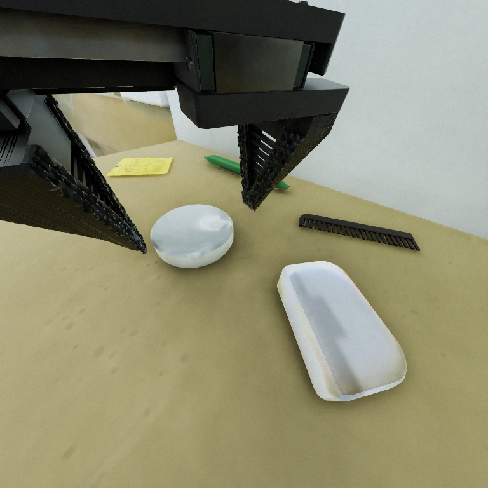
Width-wise, the white round tin comes in at 6.0 centimetres.
The breadth of the white rounded case near [326, 317] is about 3.9 centimetres.
The nearer to the camera, of the yellow packet and the white round tin, is the white round tin.
The white rounded case near [326, 317] appears at a camera distance of 7.2 centimetres.
